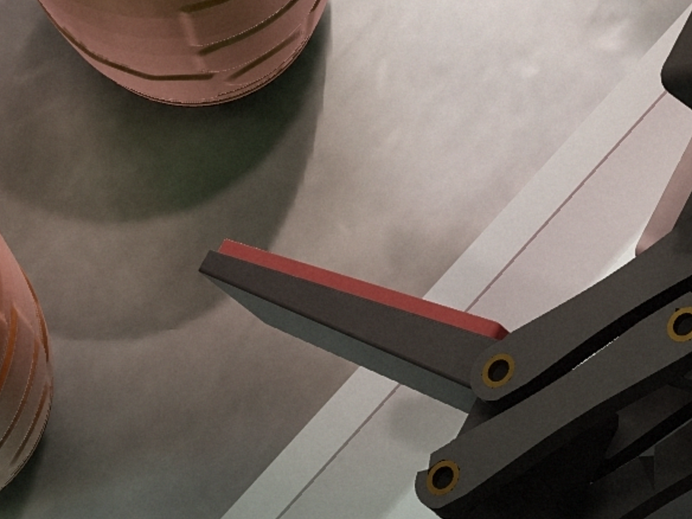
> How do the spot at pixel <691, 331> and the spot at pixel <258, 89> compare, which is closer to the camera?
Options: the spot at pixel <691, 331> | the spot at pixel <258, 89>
the spot at pixel <691, 331>
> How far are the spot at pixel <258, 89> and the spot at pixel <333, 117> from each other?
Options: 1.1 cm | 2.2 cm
2.2 cm
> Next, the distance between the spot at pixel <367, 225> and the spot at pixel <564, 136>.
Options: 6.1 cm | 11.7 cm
6.1 cm
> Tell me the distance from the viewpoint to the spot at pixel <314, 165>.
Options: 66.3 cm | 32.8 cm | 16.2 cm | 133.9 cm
66.3 cm
